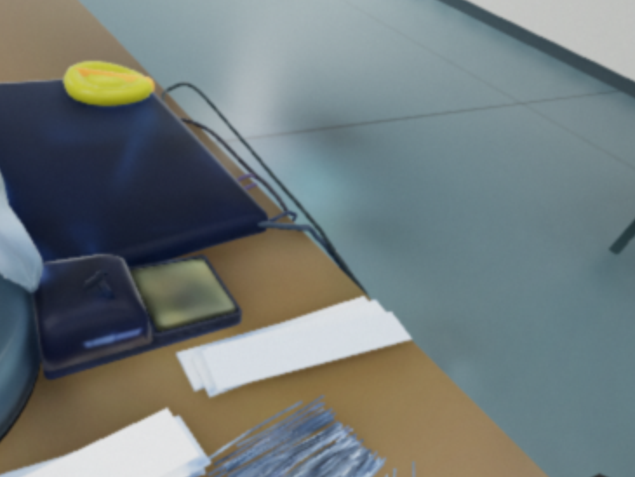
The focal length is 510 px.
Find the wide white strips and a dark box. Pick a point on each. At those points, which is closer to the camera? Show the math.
Wide white strips: pixel (315, 350), depth ≈ 39.9 cm
Dark box: pixel (77, 295), depth ≈ 34.3 cm
Comparison: 34.3 < 39.9
Answer: dark box
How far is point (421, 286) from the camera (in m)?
1.736
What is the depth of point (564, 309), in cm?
183.8
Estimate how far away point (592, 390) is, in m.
1.551
